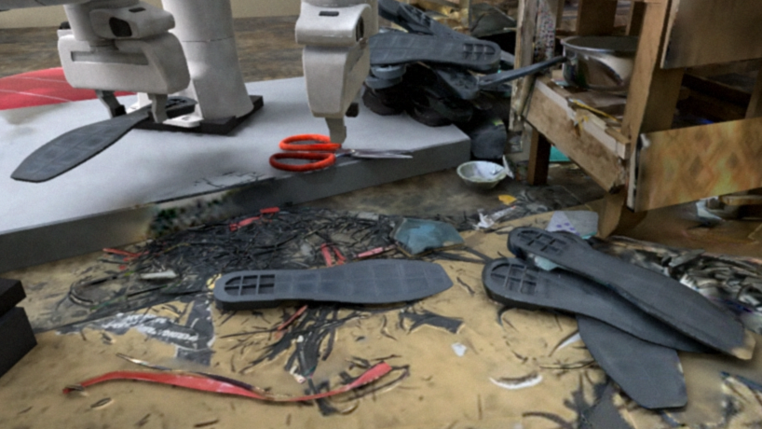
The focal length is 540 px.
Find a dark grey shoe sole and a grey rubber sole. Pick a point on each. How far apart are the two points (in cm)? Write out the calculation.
Dark grey shoe sole: at (588, 264), depth ≈ 65.4 cm
Grey rubber sole: at (341, 278), depth ≈ 66.7 cm
Gap in the image plane ≈ 30.0 cm
Depth gap = 66.7 - 65.4 = 1.3 cm
Distance = sqrt(gap in the image plane^2 + depth gap^2) = sqrt(30.0^2 + 1.3^2) = 30.0 cm
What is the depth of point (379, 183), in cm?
92.7
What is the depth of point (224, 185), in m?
0.80
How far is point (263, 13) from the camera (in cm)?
242.1
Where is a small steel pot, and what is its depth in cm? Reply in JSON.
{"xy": [600, 61], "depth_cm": 80.1}
